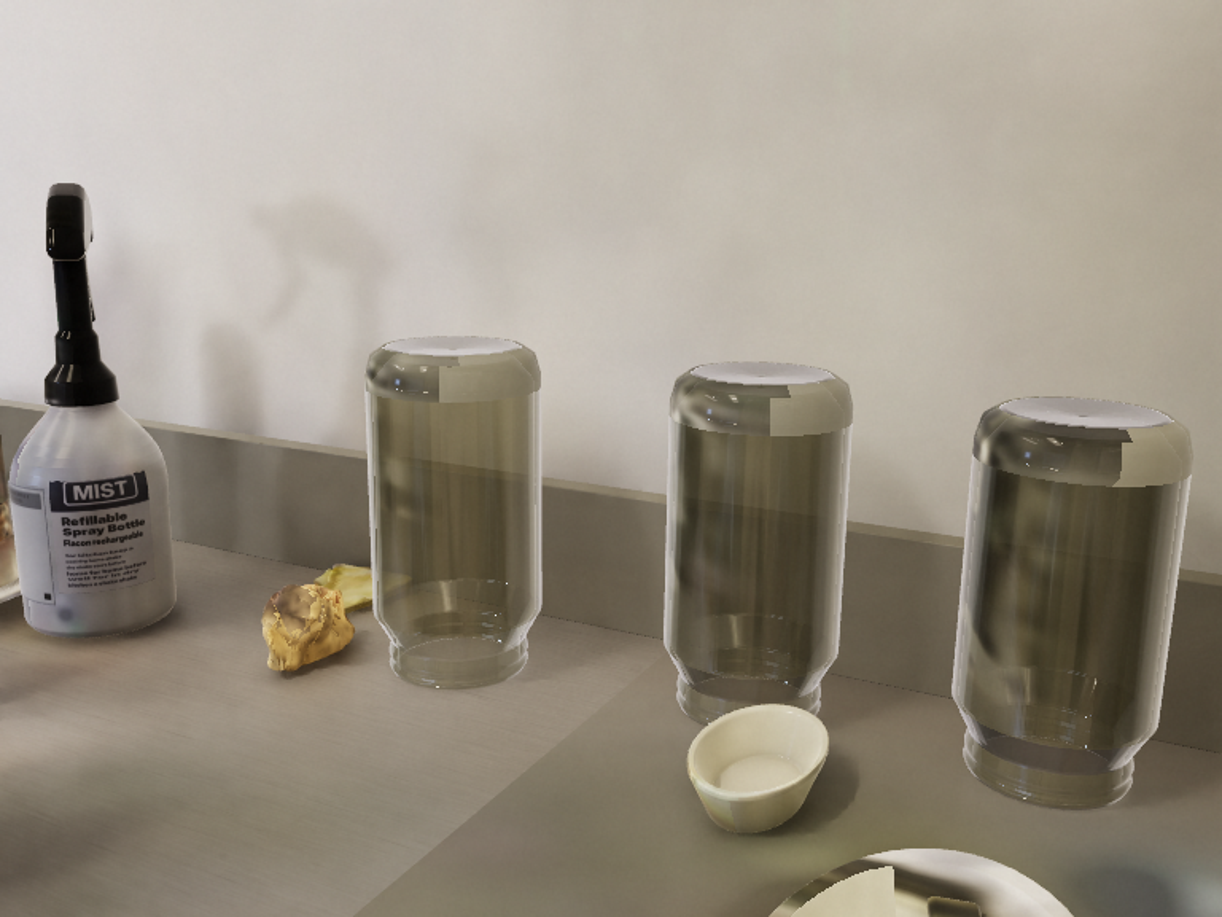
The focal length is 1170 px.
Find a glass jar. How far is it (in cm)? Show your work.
Pixel: (457, 401)
Edges: (452, 336), (452, 690)
Size in the image = 690 - 336 = 354 px
Physical size ~ 22.4 cm
Distance = focal length * physical size / size in the image = 1170 * 22.4 / 354 = 74.0 cm
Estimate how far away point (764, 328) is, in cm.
76.6
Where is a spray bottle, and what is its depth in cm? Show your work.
Pixel: (88, 457)
Edges: (82, 406), (99, 636)
Size in the image = sqrt((99 - 82)**2 + (636 - 406)**2) = 231 px
Physical size ~ 15.9 cm
Distance = focal length * physical size / size in the image = 1170 * 15.9 / 231 = 80.5 cm
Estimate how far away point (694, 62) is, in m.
0.75
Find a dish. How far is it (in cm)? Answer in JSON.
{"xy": [750, 795], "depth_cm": 56.3}
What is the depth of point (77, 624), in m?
0.81
